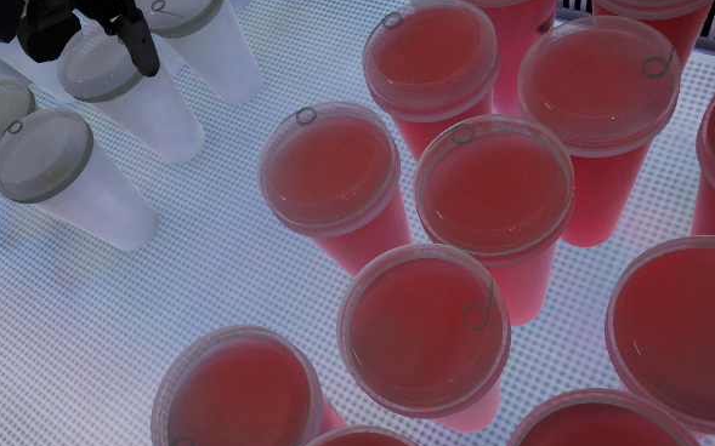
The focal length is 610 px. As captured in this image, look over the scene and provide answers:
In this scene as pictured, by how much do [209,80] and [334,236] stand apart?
0.336 metres

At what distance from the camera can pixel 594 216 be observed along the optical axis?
0.441 m

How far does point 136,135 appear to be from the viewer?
613mm

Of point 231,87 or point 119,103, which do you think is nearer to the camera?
point 119,103

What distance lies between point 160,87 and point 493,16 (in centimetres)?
32.0

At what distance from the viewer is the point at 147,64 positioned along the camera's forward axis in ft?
1.727

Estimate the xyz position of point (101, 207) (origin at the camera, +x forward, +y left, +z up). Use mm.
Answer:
(555, 234, 14)

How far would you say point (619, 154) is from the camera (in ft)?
1.170

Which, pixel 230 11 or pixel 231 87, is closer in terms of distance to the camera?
pixel 230 11

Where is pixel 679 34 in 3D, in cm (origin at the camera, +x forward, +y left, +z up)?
(40.1, -21.5, 12.6)

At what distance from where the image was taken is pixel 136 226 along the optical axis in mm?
605

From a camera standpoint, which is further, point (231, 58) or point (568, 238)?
point (231, 58)

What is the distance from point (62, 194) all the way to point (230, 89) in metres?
0.218

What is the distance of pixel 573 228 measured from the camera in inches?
18.53

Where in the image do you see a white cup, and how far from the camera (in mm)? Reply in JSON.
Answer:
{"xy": [27, 169], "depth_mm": 502}

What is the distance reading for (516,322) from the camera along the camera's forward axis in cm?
47.9

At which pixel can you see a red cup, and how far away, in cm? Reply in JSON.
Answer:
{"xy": [393, 346], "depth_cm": 30.4}

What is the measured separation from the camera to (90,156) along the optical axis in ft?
1.719

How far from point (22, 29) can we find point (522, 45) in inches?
17.02
